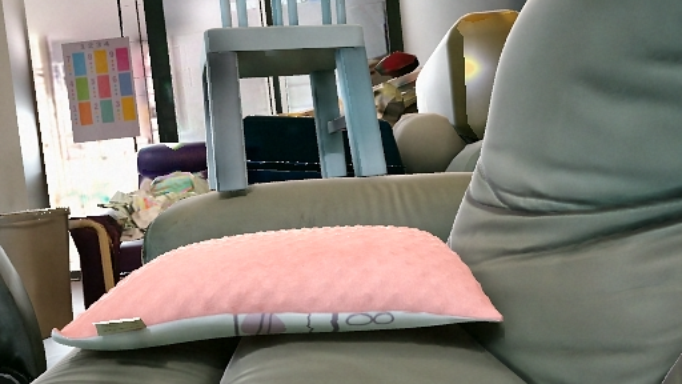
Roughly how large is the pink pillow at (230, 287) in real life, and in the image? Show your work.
Real size ~ 38.8 cm
Opposite edges: (99, 297), (469, 270)
Size in the image = sqrt((469 - 99)**2 + (297 - 270)**2) = 371 px
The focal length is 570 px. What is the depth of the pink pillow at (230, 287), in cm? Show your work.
Distance = focal length * real size / size in the image = 570 * 38.8 / 371 = 59.6 cm
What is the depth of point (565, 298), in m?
0.513
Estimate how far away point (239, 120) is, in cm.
100.7
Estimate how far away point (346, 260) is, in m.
0.586
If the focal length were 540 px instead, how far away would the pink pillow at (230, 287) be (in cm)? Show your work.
Distance = focal length * real size / size in the image = 540 * 38.8 / 371 = 56.5 cm
